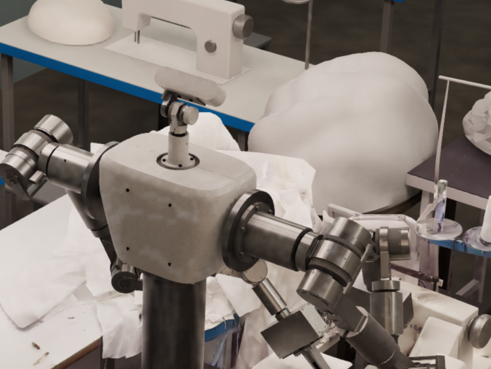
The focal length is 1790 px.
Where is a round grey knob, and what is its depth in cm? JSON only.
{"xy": [483, 327], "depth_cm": 428.2}
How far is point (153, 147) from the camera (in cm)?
381.6
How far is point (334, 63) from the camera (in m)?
5.74
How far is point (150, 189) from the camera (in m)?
3.71
